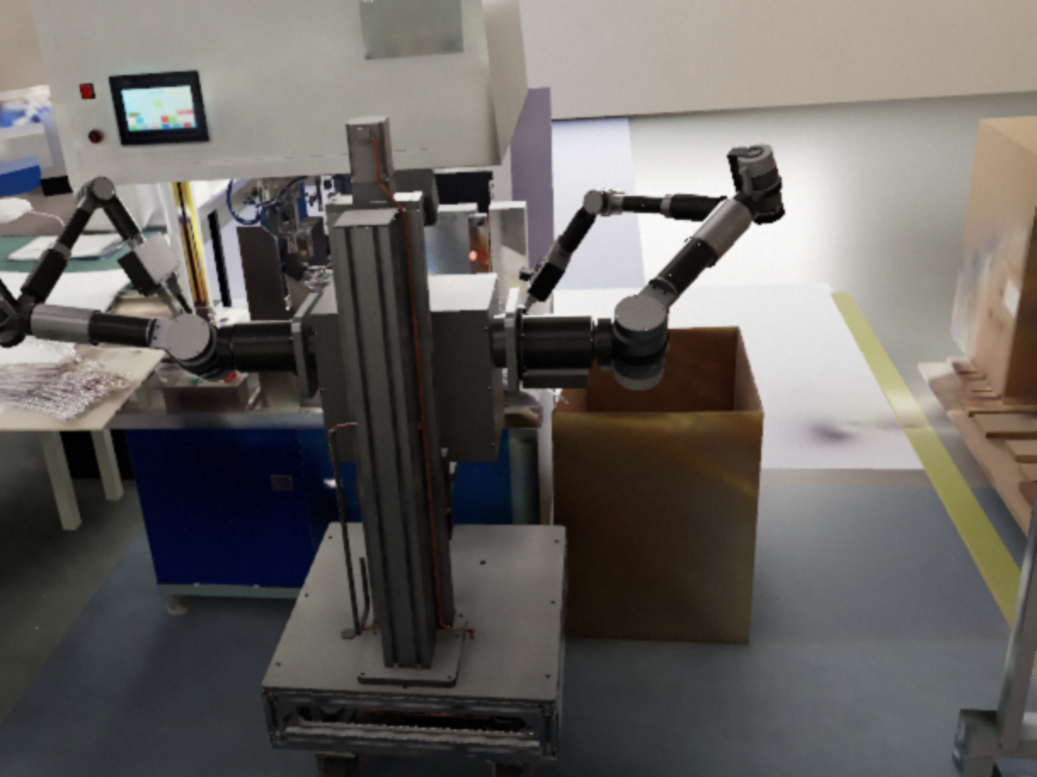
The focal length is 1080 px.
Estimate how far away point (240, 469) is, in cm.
249.6
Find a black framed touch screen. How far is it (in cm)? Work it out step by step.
Position in the image: (177, 116)
Endpoints: (114, 111), (204, 105)
Apparent size = √((204 − 114)² + (111 − 105)²) = 90 px
Physical size ≈ 19.8 cm
Distance from the camera = focal length × physical size / apparent size = 1080 × 19.8 / 90 = 237.6 cm
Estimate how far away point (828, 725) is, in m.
2.174
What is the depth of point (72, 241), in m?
2.142
